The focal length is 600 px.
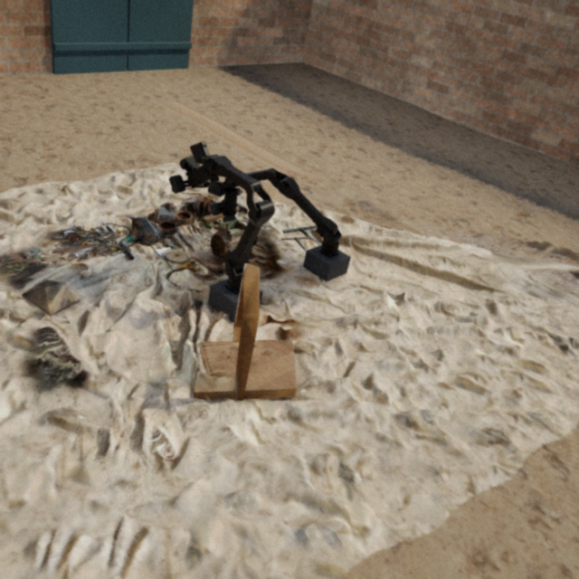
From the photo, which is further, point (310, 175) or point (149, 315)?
point (310, 175)

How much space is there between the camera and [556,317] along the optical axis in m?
2.685

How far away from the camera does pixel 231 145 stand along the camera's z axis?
3.902 metres

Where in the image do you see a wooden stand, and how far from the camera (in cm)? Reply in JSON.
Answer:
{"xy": [225, 378], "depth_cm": 190.4}

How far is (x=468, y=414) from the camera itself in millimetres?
2018

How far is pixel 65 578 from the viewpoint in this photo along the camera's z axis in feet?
4.325

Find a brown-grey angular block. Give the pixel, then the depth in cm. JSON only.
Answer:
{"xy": [44, 296], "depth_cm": 210.8}

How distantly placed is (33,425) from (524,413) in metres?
1.568

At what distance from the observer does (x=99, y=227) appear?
2.691 metres

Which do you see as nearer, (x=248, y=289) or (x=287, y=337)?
(x=248, y=289)

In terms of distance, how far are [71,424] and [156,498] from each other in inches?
13.69

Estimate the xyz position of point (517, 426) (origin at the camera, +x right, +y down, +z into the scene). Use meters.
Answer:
(0.766, 0.461, 2.013)

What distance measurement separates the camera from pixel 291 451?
5.683ft

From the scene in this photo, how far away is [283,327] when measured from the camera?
225.2 centimetres

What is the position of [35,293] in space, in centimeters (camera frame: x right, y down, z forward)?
(-90.0, 1.4, 212.1)

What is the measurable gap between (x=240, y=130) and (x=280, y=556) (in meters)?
3.238

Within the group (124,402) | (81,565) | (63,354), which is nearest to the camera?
(81,565)

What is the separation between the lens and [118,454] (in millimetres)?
1599

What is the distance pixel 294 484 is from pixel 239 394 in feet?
1.166
